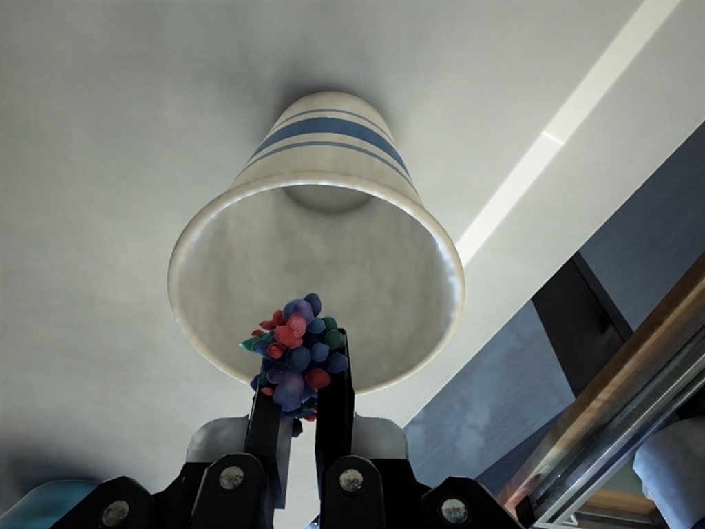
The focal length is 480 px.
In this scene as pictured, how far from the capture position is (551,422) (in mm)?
1810

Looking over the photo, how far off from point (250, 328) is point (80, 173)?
0.14 m

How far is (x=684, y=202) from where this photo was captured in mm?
1239

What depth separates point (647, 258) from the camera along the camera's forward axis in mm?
1346

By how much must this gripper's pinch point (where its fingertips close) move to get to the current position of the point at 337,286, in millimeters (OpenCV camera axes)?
(5, -15, 76)

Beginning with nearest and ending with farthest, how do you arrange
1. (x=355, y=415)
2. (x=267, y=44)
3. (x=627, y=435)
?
1. (x=355, y=415)
2. (x=267, y=44)
3. (x=627, y=435)

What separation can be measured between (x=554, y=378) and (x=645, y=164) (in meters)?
1.58

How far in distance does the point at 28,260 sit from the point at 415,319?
0.23 m

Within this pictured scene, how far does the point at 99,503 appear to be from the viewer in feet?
0.28

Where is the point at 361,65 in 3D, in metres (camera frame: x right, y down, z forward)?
(0.004, -0.088, 0.210)

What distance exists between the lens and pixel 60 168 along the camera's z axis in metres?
0.24

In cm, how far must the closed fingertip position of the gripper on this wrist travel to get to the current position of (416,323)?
5.0

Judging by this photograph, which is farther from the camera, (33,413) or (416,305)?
(33,413)

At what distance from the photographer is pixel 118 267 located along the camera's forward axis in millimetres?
277

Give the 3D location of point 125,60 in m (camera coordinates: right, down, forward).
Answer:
(-0.099, -0.089, 0.209)

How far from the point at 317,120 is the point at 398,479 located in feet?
0.41

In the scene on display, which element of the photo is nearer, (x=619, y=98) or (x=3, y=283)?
(x=619, y=98)

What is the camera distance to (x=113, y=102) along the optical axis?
220 millimetres

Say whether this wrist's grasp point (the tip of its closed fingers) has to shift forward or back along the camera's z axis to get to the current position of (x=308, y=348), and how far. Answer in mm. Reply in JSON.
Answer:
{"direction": "back", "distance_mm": 21}

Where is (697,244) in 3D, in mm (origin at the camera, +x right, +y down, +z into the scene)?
(954, -56, 1317)

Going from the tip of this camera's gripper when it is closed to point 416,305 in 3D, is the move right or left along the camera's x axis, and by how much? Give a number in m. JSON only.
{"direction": "right", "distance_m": 0.035}

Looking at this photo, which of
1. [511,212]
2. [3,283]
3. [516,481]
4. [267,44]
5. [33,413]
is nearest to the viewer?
[267,44]

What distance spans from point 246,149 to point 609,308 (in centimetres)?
56.6

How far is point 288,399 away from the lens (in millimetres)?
104

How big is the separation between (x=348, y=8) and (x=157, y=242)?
0.519 ft

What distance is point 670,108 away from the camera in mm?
222

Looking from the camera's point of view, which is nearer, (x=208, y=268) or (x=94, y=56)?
(x=208, y=268)
